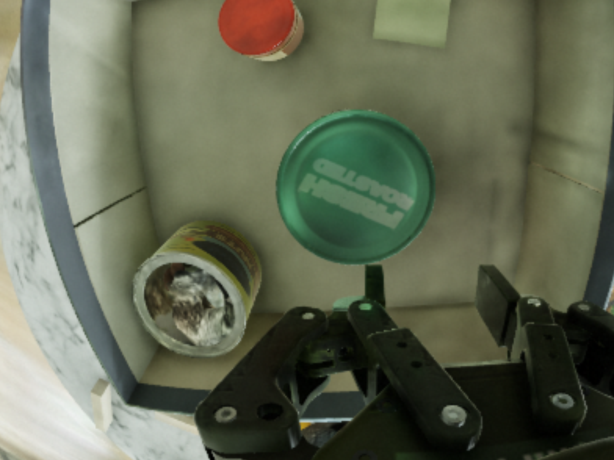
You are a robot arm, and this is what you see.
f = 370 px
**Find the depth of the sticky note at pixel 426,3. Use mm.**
roughly 213 mm

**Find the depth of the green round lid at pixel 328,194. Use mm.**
roughly 201 mm

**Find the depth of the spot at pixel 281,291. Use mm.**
roughly 304 mm

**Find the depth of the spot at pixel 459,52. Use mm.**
roughly 225 mm

